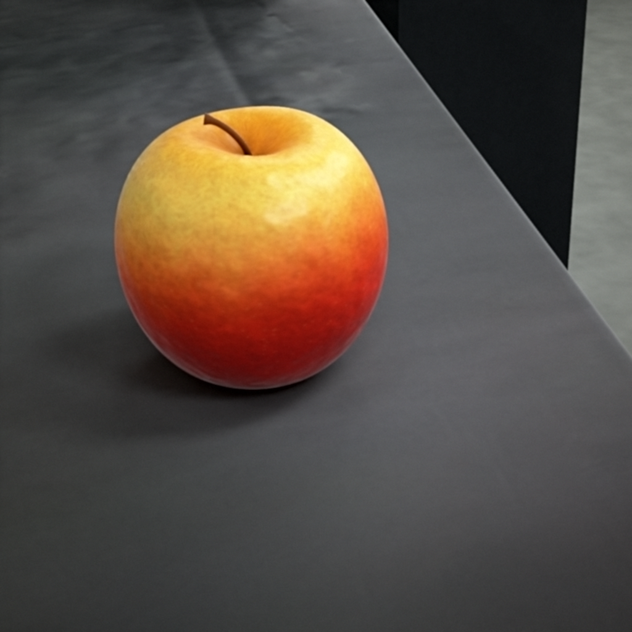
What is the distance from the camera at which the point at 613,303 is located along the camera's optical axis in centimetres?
203.9

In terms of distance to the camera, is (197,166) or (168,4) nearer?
(197,166)

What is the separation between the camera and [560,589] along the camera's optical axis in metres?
0.318

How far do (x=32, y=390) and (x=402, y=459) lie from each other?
0.327ft

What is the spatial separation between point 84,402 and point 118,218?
4.9 centimetres

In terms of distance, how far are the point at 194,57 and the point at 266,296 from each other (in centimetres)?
28.3

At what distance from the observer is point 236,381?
378mm

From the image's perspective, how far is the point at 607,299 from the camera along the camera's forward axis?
205.0 cm

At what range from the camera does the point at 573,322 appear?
1.372 feet

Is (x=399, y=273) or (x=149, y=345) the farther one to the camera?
(x=399, y=273)

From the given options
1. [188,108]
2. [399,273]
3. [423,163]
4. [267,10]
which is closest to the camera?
[399,273]

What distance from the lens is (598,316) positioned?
1.385ft

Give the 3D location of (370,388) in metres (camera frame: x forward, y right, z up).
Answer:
(0.389, 0.014, -0.019)

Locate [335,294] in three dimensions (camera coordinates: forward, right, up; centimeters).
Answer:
(36.3, 0.5, 0.5)

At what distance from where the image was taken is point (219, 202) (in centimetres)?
35.3

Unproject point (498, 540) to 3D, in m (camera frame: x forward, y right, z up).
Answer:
(0.333, 0.040, -0.049)

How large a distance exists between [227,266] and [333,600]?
0.084 metres

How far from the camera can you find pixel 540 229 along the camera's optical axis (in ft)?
3.729

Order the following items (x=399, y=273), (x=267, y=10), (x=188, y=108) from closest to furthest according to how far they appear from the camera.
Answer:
1. (x=399, y=273)
2. (x=188, y=108)
3. (x=267, y=10)

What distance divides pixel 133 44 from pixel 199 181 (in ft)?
0.964

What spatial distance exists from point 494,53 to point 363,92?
1.639 ft

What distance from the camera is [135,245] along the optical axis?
0.365m

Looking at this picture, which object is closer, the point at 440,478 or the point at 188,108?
the point at 440,478
